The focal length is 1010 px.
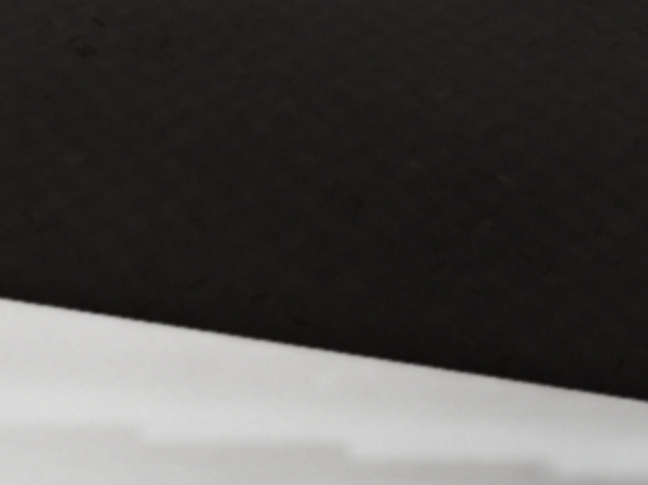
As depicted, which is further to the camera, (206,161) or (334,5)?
(334,5)

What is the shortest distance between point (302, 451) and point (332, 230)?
62mm

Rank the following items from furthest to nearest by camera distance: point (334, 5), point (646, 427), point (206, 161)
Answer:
point (334, 5), point (206, 161), point (646, 427)

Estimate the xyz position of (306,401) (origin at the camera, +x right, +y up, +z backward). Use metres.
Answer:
(-0.003, -0.028, -0.175)

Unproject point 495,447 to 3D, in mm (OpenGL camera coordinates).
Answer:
(29, -35, -171)

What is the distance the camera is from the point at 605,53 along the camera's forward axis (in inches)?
10.57

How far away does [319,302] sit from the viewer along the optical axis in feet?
0.663

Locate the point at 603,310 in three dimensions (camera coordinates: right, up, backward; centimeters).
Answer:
(5.6, -1.4, -20.5)

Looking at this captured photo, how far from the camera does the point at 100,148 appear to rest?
232 millimetres

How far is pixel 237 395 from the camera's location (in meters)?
0.175

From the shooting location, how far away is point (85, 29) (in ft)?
0.868

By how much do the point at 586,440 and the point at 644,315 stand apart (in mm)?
42

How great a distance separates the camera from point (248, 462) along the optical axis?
0.544 feet

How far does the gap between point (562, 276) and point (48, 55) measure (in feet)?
0.453

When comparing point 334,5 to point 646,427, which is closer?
point 646,427

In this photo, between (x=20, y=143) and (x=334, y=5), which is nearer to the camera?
(x=20, y=143)

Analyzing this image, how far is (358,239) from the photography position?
216 mm

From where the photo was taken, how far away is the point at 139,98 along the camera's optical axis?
24.5 cm

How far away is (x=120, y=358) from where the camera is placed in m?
0.180

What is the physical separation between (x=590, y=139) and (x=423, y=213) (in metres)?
0.049

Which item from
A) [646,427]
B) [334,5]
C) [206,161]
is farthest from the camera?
[334,5]

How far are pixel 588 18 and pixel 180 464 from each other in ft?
0.585
